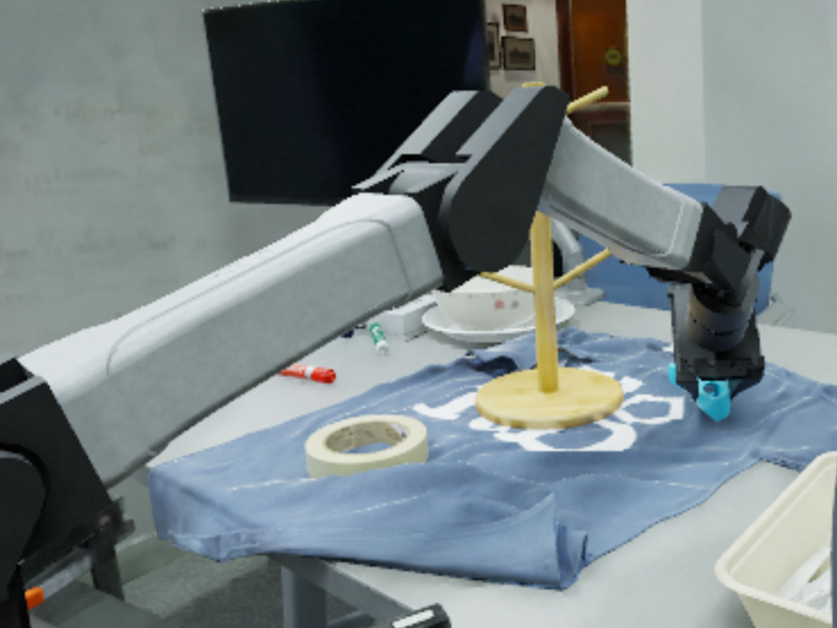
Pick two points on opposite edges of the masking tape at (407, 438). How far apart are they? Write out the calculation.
Actual size ≈ 11.0 cm
Edge pixels: (306, 454), (425, 433)
Size in pixels = √((425 − 306)² + (454 − 433)²) = 121 px
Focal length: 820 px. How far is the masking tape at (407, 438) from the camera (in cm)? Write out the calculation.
Distance from the camera = focal length × actual size ÷ size in pixels = 820 × 11.0 ÷ 121 = 74.5 cm
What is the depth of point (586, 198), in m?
0.548
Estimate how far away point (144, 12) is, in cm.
171.6
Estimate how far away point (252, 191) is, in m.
1.609
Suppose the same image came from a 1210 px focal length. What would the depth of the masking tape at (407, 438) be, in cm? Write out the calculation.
Distance from the camera = focal length × actual size ÷ size in pixels = 1210 × 11.0 ÷ 121 = 110.0 cm
